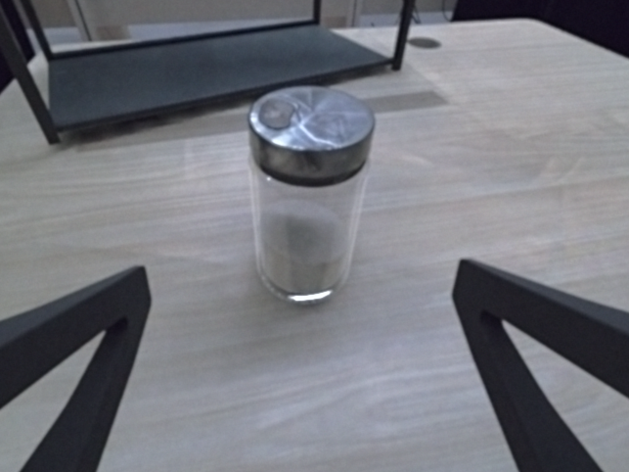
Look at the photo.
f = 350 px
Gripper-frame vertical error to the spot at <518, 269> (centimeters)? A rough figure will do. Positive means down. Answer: 7
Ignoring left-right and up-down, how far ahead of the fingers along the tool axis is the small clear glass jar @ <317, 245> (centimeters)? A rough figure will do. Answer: 6
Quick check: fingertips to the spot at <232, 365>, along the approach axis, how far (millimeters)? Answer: 43
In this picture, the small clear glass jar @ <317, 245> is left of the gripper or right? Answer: right
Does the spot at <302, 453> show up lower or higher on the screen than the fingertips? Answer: Lower
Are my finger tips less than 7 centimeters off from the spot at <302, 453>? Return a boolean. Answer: False
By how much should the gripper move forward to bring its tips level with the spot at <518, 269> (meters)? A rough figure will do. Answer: 0.10
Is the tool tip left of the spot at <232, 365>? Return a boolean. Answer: False
